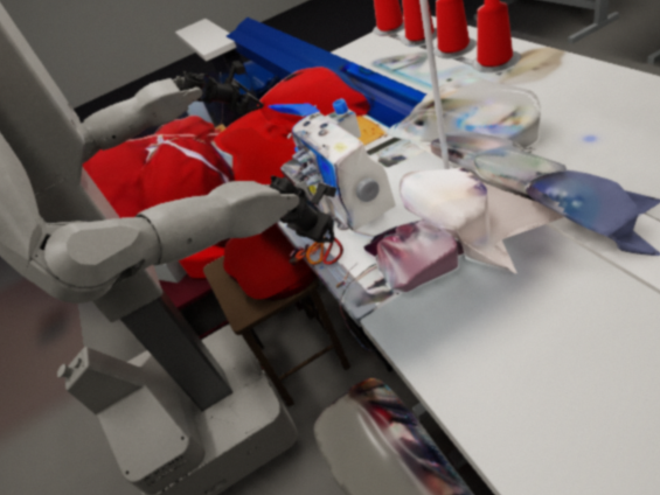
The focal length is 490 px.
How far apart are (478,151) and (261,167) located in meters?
0.760

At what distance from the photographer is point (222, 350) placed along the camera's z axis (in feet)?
6.144

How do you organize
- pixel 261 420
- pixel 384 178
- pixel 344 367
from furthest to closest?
pixel 344 367 > pixel 261 420 > pixel 384 178

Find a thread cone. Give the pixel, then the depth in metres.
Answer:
[495, 40], 0.935 metres

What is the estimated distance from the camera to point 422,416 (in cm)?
171.3

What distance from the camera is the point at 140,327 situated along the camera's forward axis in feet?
4.612

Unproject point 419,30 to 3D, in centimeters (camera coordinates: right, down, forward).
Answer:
(21.0, -50.7, 114.1)

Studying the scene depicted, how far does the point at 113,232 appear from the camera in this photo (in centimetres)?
76.6

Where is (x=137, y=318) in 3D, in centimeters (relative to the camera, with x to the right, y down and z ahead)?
(-54.0, 19.7, 138.4)

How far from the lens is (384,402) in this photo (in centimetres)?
131.7

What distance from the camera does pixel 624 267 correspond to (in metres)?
1.062

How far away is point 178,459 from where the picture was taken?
149.7 centimetres

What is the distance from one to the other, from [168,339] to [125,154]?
1.023m

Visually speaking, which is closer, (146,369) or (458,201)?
(458,201)

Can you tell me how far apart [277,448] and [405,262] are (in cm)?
91.1

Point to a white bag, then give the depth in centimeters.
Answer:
(452,203), 115.6 centimeters

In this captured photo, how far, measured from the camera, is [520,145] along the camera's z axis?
4.679ft

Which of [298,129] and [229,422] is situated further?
[229,422]

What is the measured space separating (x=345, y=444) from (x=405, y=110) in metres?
1.131
